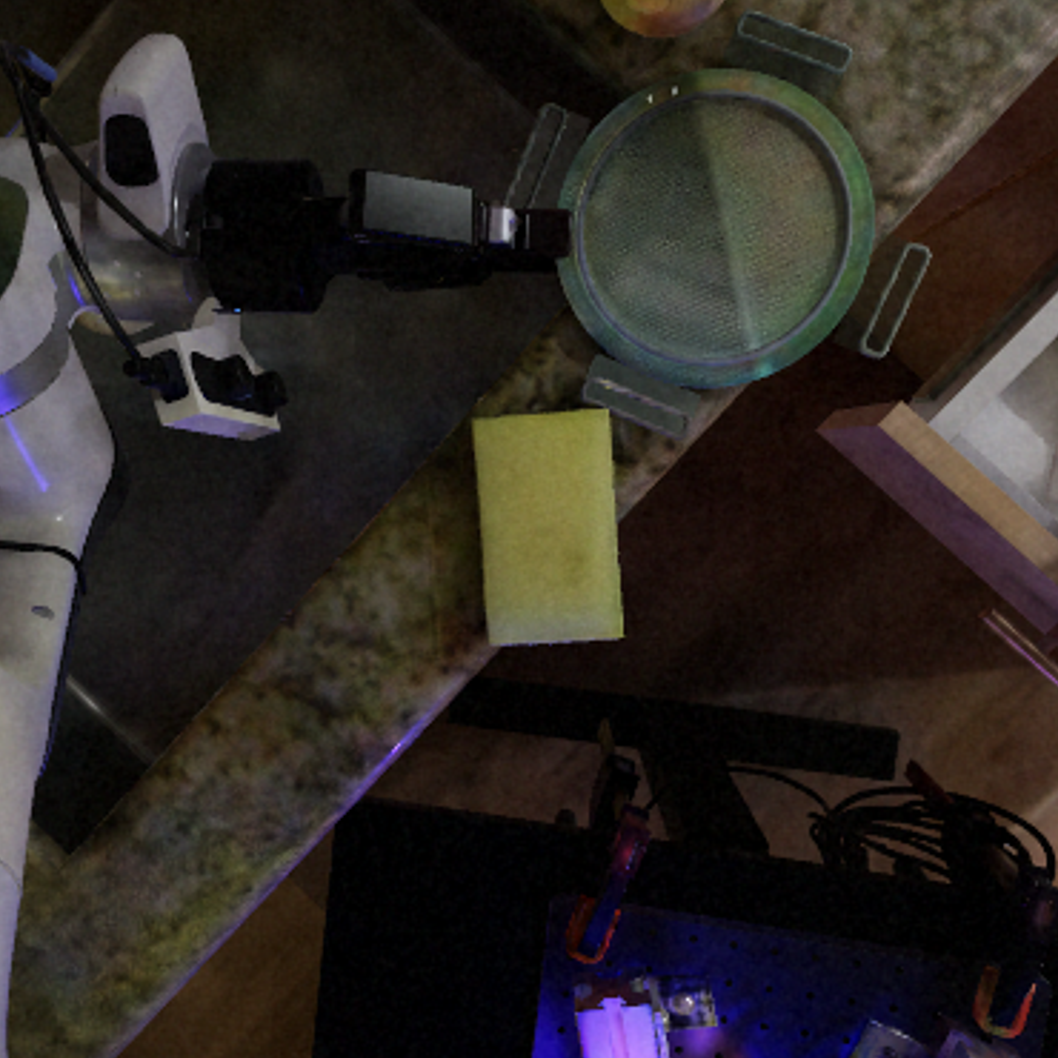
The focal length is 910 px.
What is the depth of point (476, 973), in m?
0.618
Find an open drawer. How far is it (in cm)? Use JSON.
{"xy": [979, 507], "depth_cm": 48.5}
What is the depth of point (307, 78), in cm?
62.4
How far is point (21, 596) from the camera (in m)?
0.406
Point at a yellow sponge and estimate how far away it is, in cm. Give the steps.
Location: (536, 559)
Edges: (540, 414), (554, 643)
Apparent size = sqrt((554 - 540)^2 + (643 - 414)^2) = 229 px
Physical size: about 11.3 cm
Depth = focal length * physical size / apparent size = 910 * 11.3 / 229 = 44.9 cm
